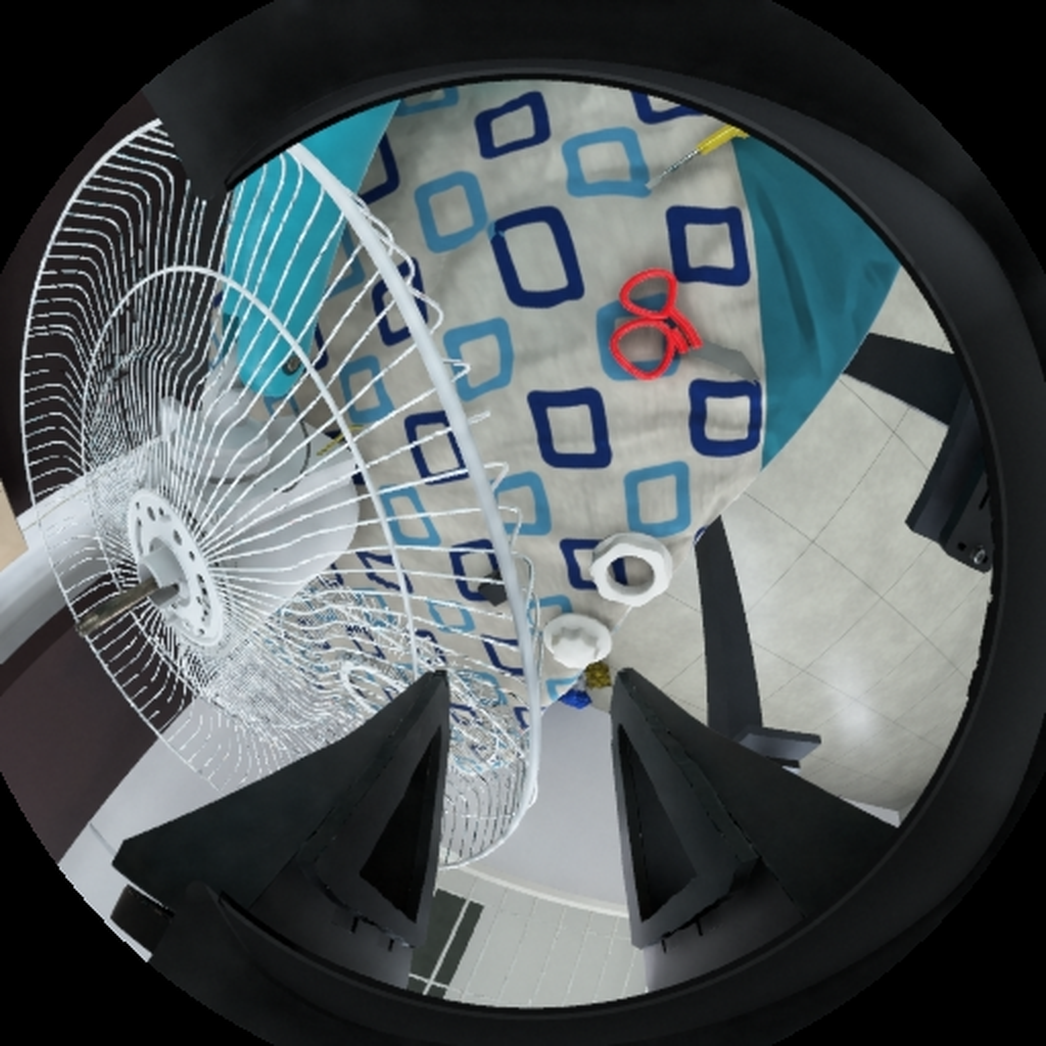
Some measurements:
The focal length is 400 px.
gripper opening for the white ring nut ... 5.5 centimeters.
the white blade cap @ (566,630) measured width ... 5.1 centimeters.
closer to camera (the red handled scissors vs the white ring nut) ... The red handled scissors.
